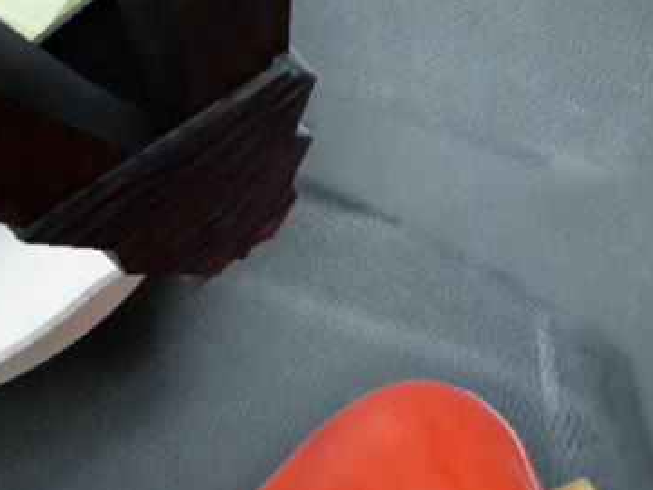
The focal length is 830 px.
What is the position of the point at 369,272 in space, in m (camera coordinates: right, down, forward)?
(0.009, 0.006, 0.168)

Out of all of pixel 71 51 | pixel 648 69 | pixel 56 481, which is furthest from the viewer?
pixel 648 69

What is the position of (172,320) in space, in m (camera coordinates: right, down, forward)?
(-0.030, 0.015, 0.167)

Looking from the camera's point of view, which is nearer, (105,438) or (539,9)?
(105,438)

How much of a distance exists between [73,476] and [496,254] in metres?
0.092

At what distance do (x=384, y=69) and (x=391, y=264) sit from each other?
45mm

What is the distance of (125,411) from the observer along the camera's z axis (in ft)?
0.530

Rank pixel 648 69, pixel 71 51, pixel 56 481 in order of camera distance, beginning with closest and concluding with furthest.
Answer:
pixel 71 51 < pixel 56 481 < pixel 648 69

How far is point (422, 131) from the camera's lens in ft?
0.583

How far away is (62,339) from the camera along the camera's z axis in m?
0.138

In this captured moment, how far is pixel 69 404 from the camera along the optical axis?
163 mm

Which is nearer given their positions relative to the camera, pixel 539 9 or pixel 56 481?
pixel 56 481

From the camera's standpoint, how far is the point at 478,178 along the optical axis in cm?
17.4

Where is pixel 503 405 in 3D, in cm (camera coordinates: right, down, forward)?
(3.5, 3.1, 15.9)

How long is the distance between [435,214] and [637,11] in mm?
69

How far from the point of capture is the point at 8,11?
14.9 centimetres

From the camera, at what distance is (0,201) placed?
6.0 cm

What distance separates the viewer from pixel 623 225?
0.169 metres

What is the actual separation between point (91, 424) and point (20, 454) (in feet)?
0.044

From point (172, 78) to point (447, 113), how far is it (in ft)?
0.398

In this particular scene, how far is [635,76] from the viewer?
0.180 meters
